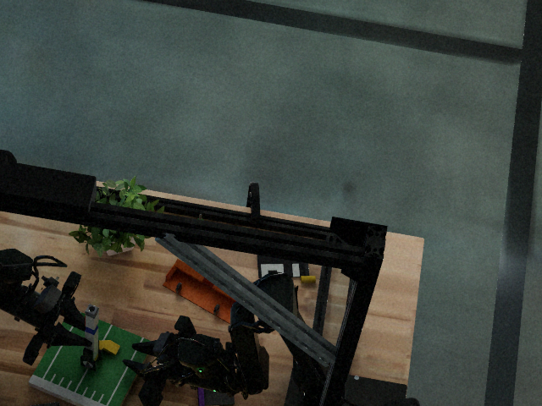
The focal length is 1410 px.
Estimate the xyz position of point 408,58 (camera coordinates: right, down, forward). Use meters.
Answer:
(0.400, -0.419, 4.112)

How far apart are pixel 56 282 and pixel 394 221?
150.6 centimetres

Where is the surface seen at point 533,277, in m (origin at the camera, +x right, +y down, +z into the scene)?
(0.691, 0.197, 3.726)

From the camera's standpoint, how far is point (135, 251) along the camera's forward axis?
2.738 m

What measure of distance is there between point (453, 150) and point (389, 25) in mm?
475

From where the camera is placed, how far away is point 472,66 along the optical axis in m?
4.117

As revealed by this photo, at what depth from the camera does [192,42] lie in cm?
407.6

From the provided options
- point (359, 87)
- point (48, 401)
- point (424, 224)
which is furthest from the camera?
point (359, 87)

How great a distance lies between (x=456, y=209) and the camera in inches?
150.71

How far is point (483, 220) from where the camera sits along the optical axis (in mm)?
3815

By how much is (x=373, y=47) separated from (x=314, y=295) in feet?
5.104

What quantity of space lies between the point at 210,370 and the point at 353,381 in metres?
0.309

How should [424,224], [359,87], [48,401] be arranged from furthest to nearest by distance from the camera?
[359,87]
[424,224]
[48,401]

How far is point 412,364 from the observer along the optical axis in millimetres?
3551

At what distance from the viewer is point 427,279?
12.121ft

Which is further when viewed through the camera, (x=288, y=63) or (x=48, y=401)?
(x=288, y=63)

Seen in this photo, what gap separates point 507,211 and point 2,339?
169.0cm

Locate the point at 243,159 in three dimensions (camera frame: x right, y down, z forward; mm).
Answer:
(-75, -119, 3859)

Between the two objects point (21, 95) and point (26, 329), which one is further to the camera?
point (21, 95)

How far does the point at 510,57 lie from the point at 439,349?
101.6 centimetres

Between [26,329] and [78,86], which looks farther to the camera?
[78,86]

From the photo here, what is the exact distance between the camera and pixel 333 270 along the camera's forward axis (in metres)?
2.754

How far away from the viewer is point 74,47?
13.214ft
